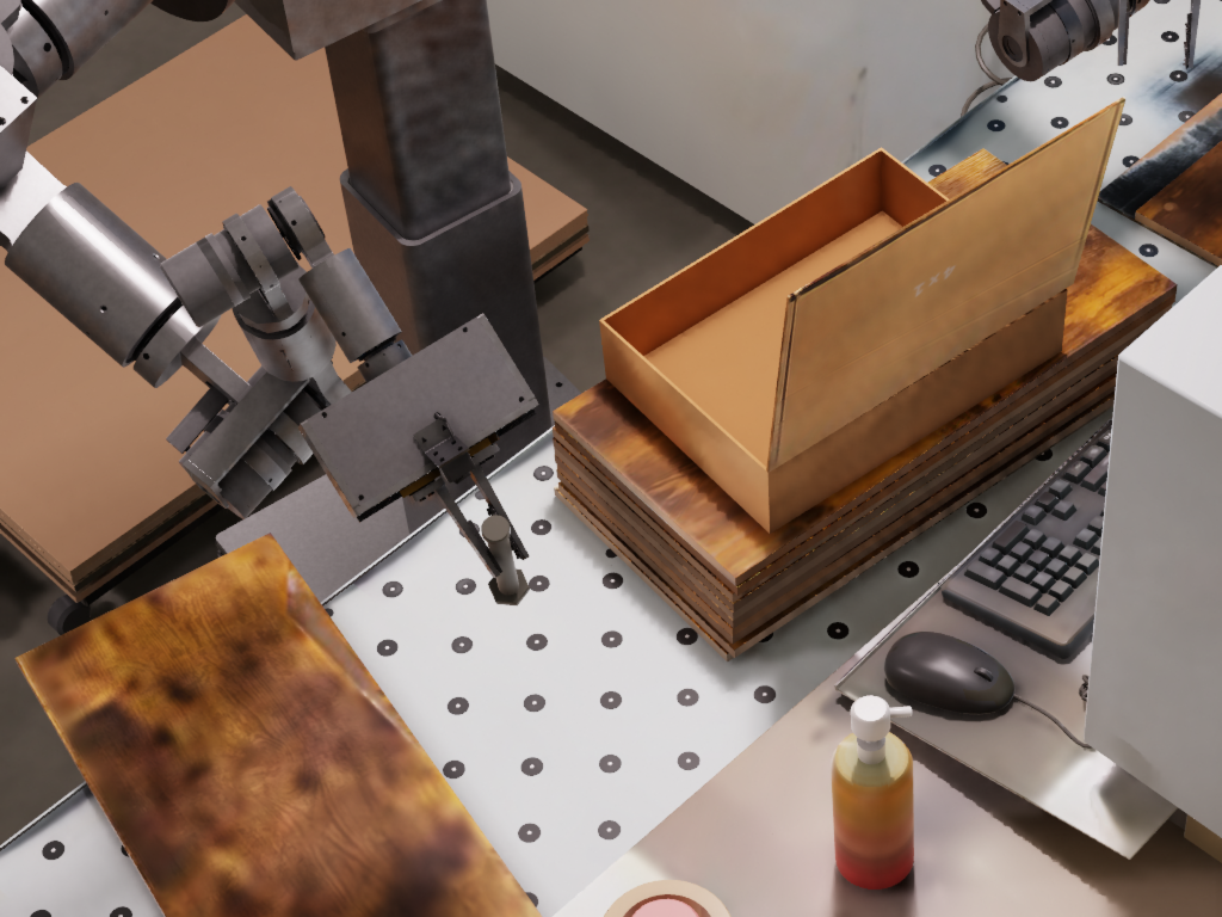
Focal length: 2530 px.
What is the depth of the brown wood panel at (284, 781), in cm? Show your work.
Physical span ≈ 27.5 cm
Edges: (144, 882), (393, 705)
Span in the image = √((393 − 144)² + (882 − 705)²) = 305 px
Distance = focal length × physical span ÷ span in the image = 2530 × 27.5 ÷ 305 = 228.1 cm
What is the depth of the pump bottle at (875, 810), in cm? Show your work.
Physical span ≈ 6.3 cm
Edges: (833, 812), (914, 809)
Span in the image = √((914 − 833)² + (812 − 809)²) = 81 px
Distance = focal length × physical span ÷ span in the image = 2530 × 6.3 ÷ 81 = 196.8 cm
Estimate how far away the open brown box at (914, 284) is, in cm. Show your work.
Physical span ≈ 46.4 cm
Edges: (668, 436), (1106, 167)
Span in the image = √((1106 − 668)² + (436 − 167)²) = 514 px
Distance = focal length × physical span ÷ span in the image = 2530 × 46.4 ÷ 514 = 228.4 cm
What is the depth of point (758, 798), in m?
2.108
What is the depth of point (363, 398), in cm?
192.7
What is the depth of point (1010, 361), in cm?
236.1
